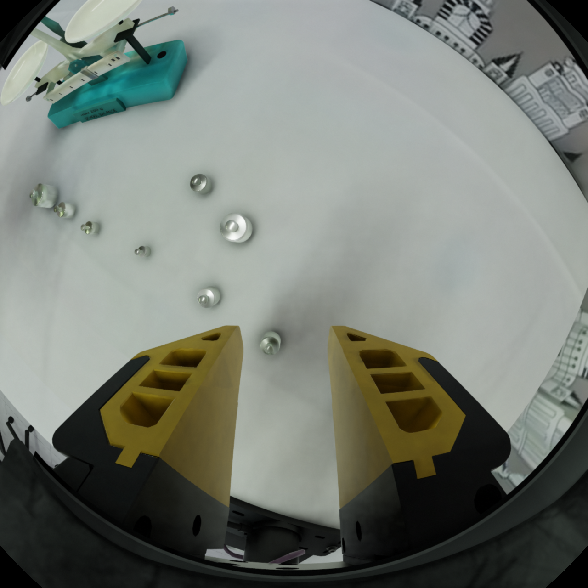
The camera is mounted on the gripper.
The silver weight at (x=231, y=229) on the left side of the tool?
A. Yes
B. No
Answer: A
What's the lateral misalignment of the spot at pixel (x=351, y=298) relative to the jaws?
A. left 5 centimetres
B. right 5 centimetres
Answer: B
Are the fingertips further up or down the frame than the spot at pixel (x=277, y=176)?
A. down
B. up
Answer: A
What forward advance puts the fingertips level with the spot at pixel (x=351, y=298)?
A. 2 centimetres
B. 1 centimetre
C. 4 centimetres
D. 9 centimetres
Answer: D
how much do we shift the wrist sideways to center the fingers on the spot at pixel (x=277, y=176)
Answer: Left 1 centimetre
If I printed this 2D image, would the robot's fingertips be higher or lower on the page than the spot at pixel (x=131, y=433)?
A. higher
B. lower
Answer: A
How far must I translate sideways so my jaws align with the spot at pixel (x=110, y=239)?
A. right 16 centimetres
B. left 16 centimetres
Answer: B
